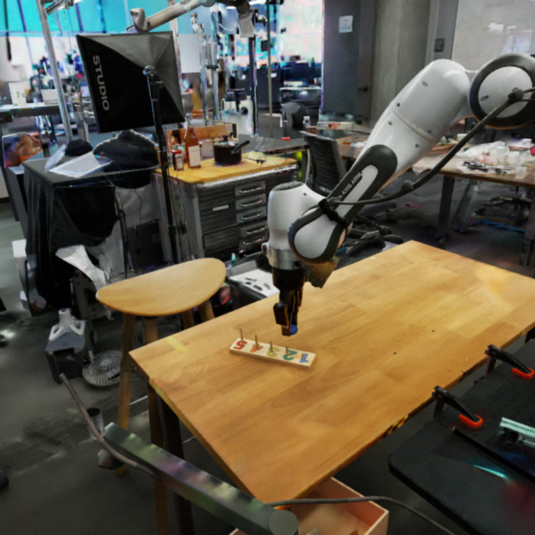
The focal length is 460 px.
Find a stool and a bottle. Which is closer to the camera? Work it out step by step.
Stool: at (207, 278), depth ≈ 146.7 cm
Bottle: at (193, 146), depth ≈ 244.7 cm
Comparison: 146.7 < 244.7
Closer to the camera: stool
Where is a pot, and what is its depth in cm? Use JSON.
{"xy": [220, 157], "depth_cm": 252.5}
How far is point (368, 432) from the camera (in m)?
0.90
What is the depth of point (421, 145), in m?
0.78
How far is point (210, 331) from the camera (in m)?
1.26
